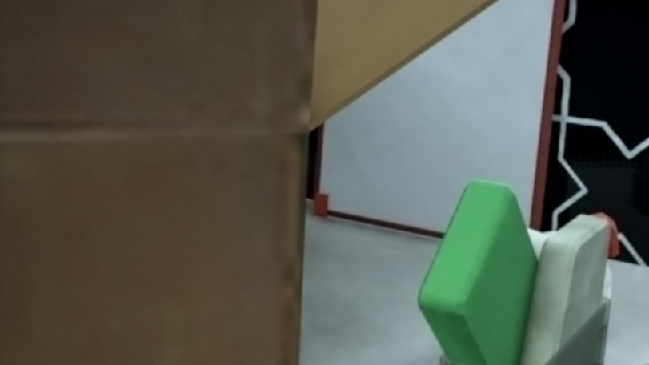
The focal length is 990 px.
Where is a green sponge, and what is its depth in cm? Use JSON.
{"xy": [479, 273], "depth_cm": 42.7}
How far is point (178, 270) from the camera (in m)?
0.398
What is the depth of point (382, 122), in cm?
80.3
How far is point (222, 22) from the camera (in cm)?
37.2
